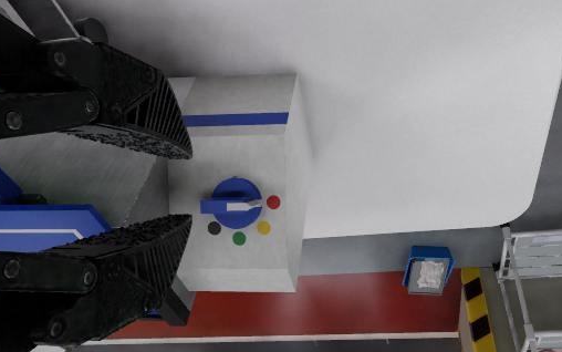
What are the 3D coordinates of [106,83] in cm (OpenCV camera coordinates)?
(-5.1, -2.7, 13.0)

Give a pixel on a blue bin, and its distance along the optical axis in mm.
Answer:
[444,254], 1798 mm

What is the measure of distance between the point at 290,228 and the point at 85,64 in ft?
0.571

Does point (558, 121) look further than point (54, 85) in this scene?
Yes

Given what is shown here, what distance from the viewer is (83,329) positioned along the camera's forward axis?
0.120 m

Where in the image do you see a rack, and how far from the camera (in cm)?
(529, 252), 164.4 cm

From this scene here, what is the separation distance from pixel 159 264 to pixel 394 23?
0.208 meters

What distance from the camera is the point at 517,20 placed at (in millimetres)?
247

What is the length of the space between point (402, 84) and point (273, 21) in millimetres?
103

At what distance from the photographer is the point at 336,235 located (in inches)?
17.94

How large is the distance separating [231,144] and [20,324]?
0.565 ft

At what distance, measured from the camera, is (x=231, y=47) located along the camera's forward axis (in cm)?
30.0

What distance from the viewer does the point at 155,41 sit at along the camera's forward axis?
307mm

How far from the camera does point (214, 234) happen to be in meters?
0.272

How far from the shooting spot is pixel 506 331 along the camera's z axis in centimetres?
170.7

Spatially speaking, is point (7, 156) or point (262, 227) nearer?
point (262, 227)

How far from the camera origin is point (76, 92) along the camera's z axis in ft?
0.387

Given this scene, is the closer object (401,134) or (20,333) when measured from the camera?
(20,333)

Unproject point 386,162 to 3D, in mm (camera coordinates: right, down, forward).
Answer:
(96, -13, 360)
